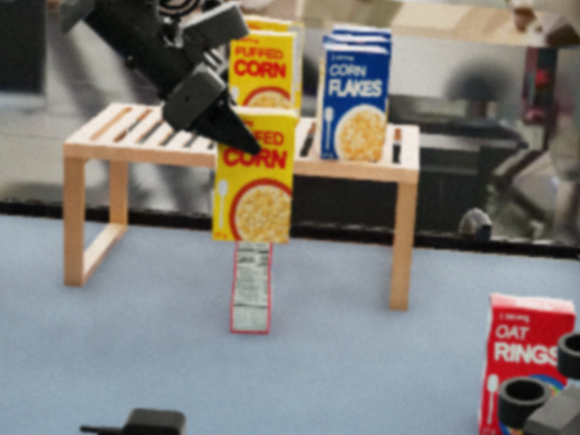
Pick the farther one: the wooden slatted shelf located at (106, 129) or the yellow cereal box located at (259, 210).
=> That would be the wooden slatted shelf.
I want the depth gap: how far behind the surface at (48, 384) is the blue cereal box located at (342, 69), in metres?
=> I'd say 0.21 m.
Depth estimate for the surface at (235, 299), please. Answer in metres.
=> Roughly 1.42 m.
